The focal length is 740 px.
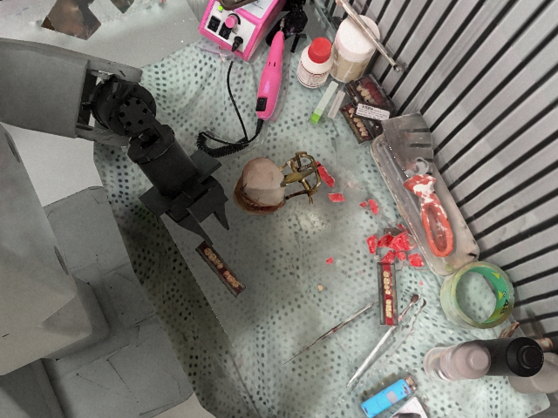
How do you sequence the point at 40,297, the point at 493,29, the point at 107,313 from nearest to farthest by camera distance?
the point at 40,297, the point at 493,29, the point at 107,313

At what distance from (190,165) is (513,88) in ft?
1.264

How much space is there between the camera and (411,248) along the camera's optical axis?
3.371 ft

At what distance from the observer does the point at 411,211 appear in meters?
1.005

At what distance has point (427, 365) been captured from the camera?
98.2 cm

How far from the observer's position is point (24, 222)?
0.583 metres

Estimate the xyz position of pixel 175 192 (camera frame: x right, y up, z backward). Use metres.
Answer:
(-0.126, 0.021, -0.900)

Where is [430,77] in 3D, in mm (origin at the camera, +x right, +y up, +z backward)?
(194, 169, -944)

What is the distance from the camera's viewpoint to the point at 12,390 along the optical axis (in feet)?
4.342

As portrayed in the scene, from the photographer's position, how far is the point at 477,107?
88.0cm

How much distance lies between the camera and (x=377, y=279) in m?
1.021

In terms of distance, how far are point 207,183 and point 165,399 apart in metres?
0.746

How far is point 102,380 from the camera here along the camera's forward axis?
4.947 ft

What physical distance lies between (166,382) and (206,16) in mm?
797

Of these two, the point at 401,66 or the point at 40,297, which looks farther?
the point at 401,66

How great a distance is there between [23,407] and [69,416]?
0.177 metres
